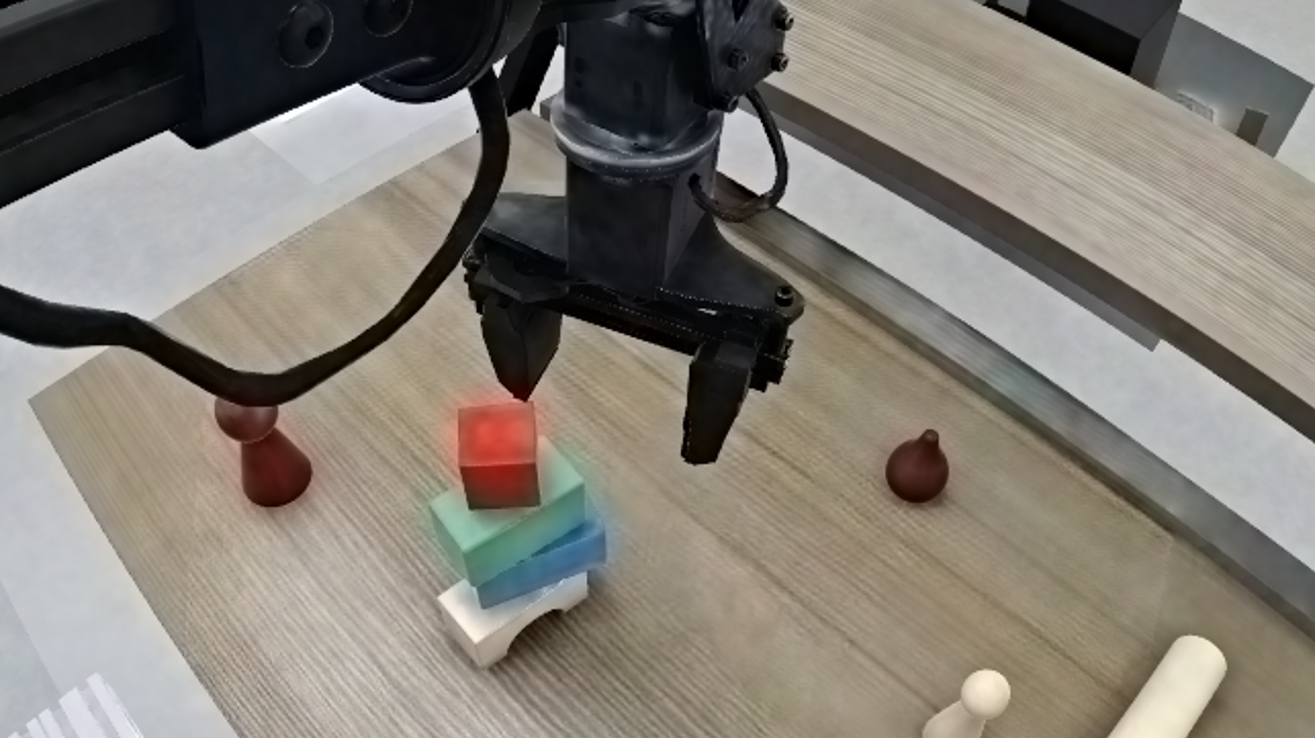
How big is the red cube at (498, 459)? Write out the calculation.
Actual size ≈ 4.0 cm
Edges: (494, 405), (502, 508)
Size in the image = √((502 − 494)² + (508 − 405)²) = 103 px
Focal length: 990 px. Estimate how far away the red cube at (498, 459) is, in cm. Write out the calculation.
Distance = focal length × actual size ÷ size in the image = 990 × 4.0 ÷ 103 = 38.4 cm
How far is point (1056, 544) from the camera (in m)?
0.457
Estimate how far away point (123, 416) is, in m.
0.528
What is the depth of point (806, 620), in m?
0.438
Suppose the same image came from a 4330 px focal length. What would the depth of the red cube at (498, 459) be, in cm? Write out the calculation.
Distance = focal length × actual size ÷ size in the image = 4330 × 4.0 ÷ 103 = 168.2 cm
